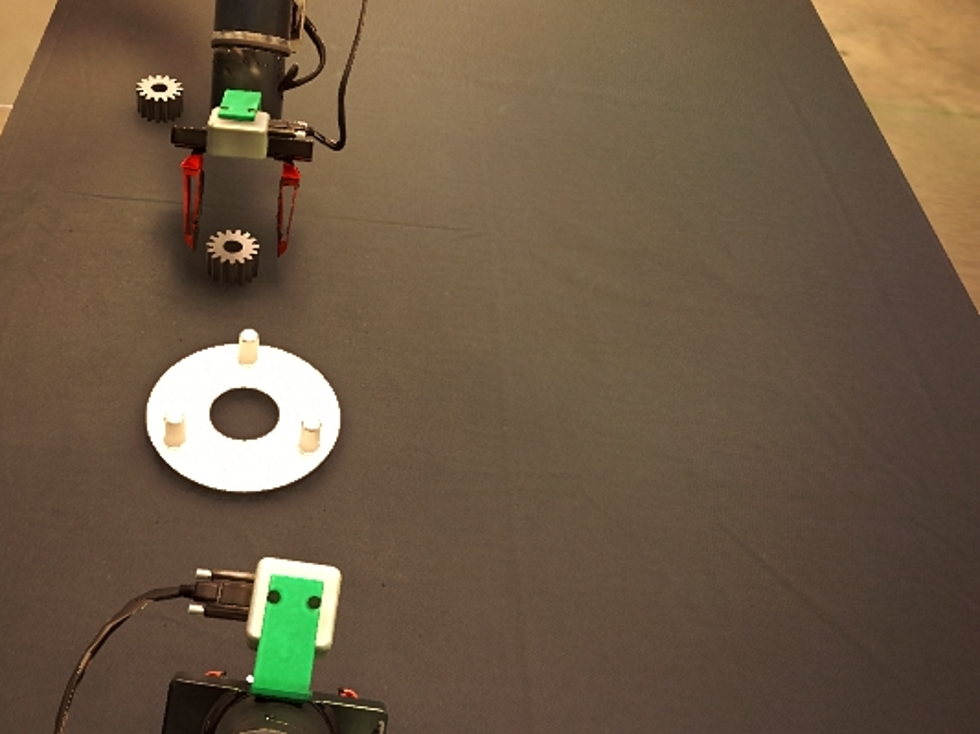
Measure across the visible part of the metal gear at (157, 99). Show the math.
Real span ~ 4.3 cm
Endpoints: (136, 99), (183, 99)
Apparent span = 183 - 136 = 47 px
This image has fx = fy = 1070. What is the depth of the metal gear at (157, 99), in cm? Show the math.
Distance from the camera = focal length * real span / apparent span = 1070 * 4.3 / 47 = 97.9 cm
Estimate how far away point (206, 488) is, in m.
0.727
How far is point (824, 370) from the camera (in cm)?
89.1
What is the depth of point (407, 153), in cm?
102.3
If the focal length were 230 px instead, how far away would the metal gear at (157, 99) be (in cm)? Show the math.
Distance from the camera = focal length * real span / apparent span = 230 * 4.3 / 47 = 21.0 cm
